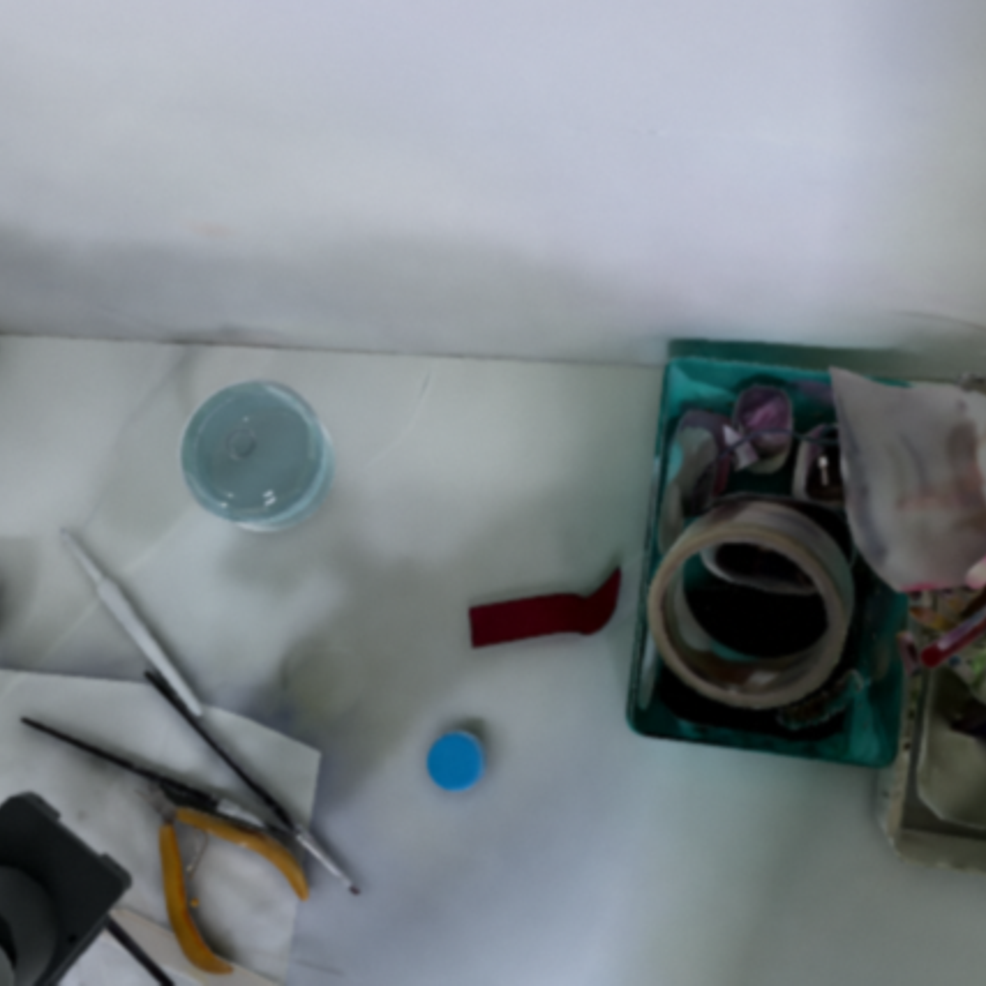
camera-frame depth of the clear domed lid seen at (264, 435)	68.5 cm
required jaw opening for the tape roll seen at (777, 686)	9.4 cm
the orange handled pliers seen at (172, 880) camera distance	67.7 cm
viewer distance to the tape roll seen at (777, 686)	63.1 cm
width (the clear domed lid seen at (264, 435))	7.8 cm
